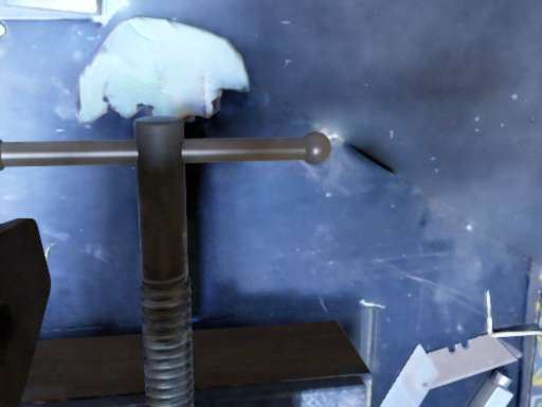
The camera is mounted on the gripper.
**Question:** Estimate the left/right move needed to align the gripper with the pale flat strip located at [402, 391]. (in inches) Use a full sentence.
**Answer:** The TCP must translate sideways to align with the pale flat strip located at [402, 391], by 2.1 inches right.

**Question:** Is the notched trapezoid blade located at [451, 366] positioned to the left or right of the gripper in this frame? Use a full sentence.
**Answer:** To grasp the notched trapezoid blade located at [451, 366], the jaws have to slide right.

**Question:** How far away is the thin cream strip located at [490, 332] from the hand's fingertips? (in inches) Reply in plain English.
**Answer:** Distance from the fingertips to the thin cream strip located at [490, 332]: 7.8 inches.

